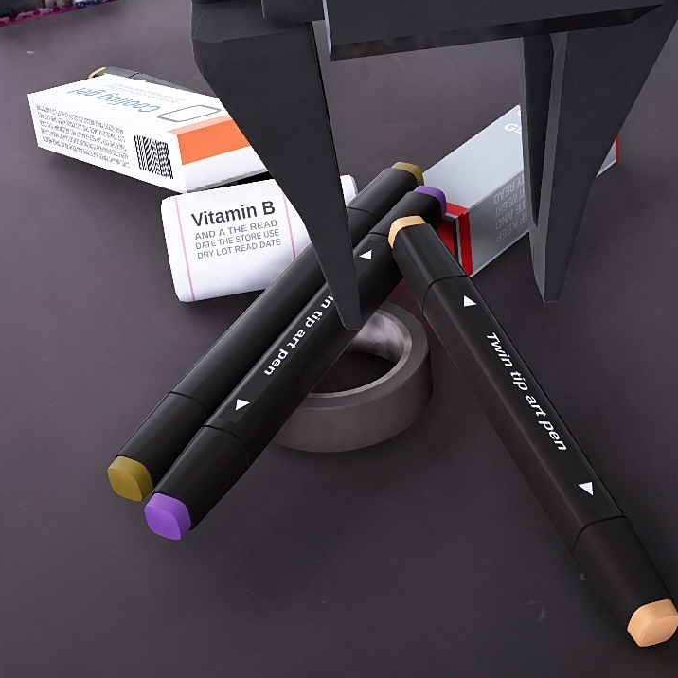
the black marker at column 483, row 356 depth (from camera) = 0.453 m.
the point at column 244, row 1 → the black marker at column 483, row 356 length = 0.174 m.
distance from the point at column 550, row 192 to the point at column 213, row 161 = 0.241 m.
